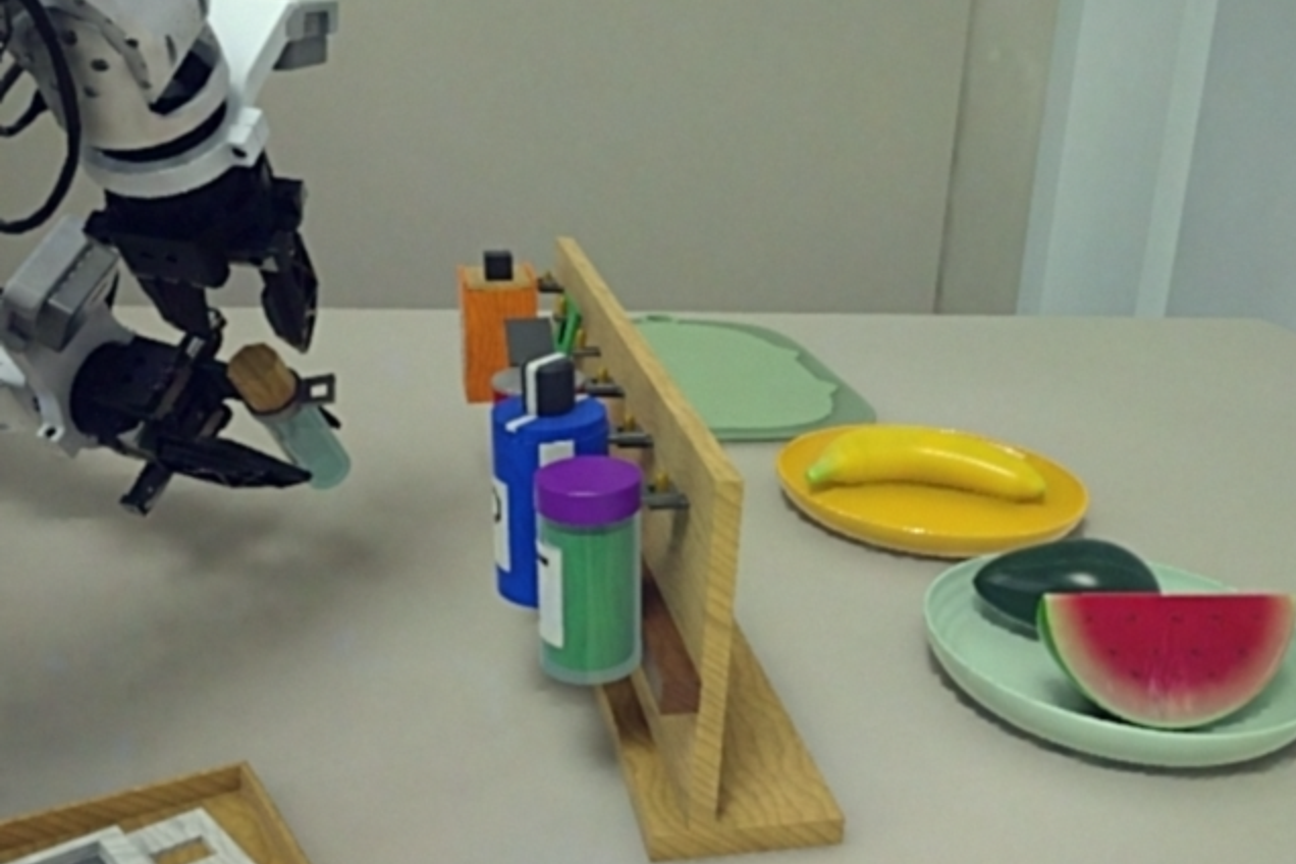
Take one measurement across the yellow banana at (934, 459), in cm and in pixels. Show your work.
Physical span ≈ 13.6 cm
Endpoints: (823, 451), (1032, 467)
Apparent span = √((1032 − 823)² + (467 − 451)²) = 210 px
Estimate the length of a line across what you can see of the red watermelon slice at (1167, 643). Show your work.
Physical span ≈ 5.9 cm
Endpoints: (1167, 595), (1167, 726)
Apparent span = 726 − 595 = 131 px
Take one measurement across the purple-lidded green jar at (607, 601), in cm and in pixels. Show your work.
Physical span ≈ 8.3 cm
Endpoints: (607, 456), (607, 682)
Apparent span = 682 − 456 = 226 px
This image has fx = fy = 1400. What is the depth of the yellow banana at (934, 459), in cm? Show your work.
Distance = focal length × physical span ÷ apparent span = 1400 × 13.6 ÷ 210 = 90.7 cm
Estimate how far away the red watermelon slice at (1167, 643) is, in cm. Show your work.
Distance = focal length × physical span ÷ apparent span = 1400 × 5.9 ÷ 131 = 63.1 cm
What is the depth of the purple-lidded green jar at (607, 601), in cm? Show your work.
Distance = focal length × physical span ÷ apparent span = 1400 × 8.3 ÷ 226 = 51.4 cm
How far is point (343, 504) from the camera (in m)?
0.82
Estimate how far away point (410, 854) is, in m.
0.51
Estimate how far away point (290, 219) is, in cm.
54.7
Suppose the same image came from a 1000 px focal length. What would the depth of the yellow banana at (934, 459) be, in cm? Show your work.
Distance = focal length × physical span ÷ apparent span = 1000 × 13.6 ÷ 210 = 64.8 cm
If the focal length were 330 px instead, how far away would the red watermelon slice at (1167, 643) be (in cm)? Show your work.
Distance = focal length × physical span ÷ apparent span = 330 × 5.9 ÷ 131 = 14.9 cm
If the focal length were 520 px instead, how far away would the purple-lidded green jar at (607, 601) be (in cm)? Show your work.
Distance = focal length × physical span ÷ apparent span = 520 × 8.3 ÷ 226 = 19.1 cm
